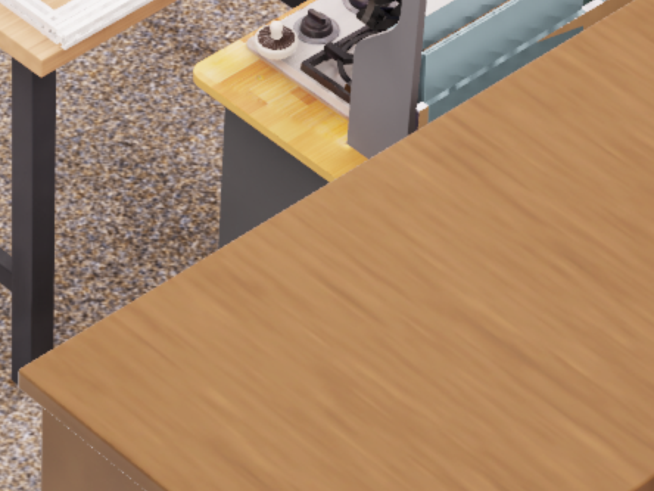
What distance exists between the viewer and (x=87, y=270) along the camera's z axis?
15.837ft

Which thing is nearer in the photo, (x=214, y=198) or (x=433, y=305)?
(x=433, y=305)

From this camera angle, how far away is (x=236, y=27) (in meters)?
5.178

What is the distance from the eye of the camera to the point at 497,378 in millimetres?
3638

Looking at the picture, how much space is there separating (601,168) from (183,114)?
1272mm

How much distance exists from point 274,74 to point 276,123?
0.258ft

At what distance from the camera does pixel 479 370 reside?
3644 millimetres

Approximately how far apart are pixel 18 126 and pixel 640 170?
2.762ft

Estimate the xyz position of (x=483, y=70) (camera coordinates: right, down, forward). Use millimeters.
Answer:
(160, -179, 4160)

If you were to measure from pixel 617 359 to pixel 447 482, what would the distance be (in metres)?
0.227

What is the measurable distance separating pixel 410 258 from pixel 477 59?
0.452 meters

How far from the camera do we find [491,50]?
4156 millimetres

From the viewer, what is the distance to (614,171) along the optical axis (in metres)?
3.854

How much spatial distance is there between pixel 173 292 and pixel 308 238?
147 millimetres

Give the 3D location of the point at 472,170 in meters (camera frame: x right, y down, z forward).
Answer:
(0.137, -0.071, 3.845)

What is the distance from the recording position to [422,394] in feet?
11.870

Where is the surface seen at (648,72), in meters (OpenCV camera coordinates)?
(0.313, -0.168, 3.965)

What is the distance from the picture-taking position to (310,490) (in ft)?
11.558

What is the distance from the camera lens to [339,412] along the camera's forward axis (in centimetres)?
359.6
